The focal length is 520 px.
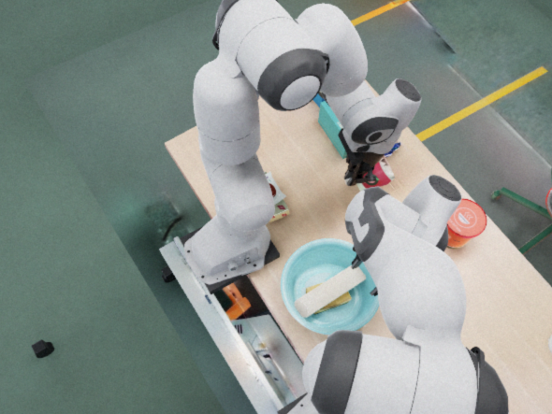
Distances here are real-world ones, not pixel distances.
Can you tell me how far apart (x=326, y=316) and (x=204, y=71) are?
2.359 ft

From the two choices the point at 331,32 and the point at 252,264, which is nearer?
the point at 331,32

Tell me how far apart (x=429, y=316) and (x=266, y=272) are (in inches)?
32.05

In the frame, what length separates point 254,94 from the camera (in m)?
0.85

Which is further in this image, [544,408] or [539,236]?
[539,236]

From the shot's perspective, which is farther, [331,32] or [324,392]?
[331,32]

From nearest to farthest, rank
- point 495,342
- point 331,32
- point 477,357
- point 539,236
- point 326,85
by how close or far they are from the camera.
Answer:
point 477,357 < point 331,32 < point 326,85 < point 495,342 < point 539,236

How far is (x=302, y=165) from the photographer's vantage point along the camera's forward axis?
1509mm

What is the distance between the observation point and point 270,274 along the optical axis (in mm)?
1352

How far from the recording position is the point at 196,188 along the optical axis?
1470 mm

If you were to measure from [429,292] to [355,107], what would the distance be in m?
0.62

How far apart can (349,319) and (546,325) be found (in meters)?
0.51

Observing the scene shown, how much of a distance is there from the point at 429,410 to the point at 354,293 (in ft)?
2.65

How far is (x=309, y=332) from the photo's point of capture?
1.28m

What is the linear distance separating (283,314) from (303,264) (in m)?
0.14

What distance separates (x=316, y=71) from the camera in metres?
0.76

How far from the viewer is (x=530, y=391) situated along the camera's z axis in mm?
1216

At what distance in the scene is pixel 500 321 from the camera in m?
1.30

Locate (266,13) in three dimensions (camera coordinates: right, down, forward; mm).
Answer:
(-14, -285, 776)

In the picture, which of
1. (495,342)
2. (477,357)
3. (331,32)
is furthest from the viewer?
(495,342)

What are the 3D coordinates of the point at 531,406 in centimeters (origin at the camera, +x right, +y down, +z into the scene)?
(60.9, 47.4, 120.0)

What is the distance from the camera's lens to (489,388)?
530 millimetres

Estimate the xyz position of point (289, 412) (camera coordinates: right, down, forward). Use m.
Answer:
(0.031, 0.466, 1.168)
